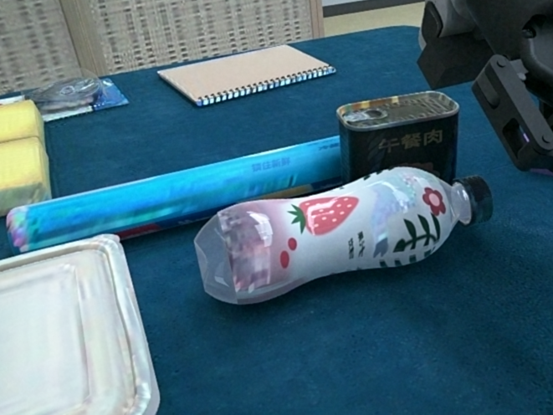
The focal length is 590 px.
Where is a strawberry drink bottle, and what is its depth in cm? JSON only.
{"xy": [390, 212], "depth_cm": 39.9}
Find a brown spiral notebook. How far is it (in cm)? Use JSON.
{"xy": [236, 69], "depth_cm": 84.0}
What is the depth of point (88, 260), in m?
0.386
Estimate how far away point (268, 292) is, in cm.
38.5
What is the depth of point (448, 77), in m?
0.398
